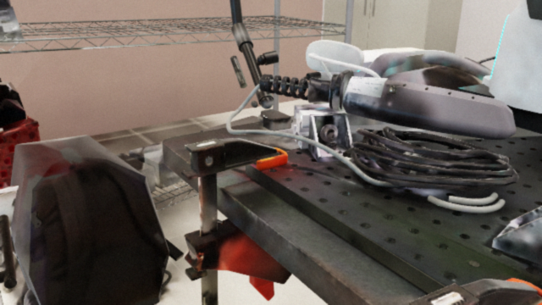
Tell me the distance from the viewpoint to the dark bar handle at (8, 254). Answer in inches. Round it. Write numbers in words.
Twenty-seven inches.
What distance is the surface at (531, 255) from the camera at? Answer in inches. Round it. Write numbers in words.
Thirteen inches.
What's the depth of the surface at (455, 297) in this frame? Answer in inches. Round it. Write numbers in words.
Nine inches.
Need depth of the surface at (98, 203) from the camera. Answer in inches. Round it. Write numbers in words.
Forty-nine inches.
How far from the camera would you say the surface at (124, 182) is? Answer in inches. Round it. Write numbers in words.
Fifty inches.
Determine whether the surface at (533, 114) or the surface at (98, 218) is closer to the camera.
The surface at (533, 114).
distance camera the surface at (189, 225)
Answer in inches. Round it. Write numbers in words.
Seventy-one inches.
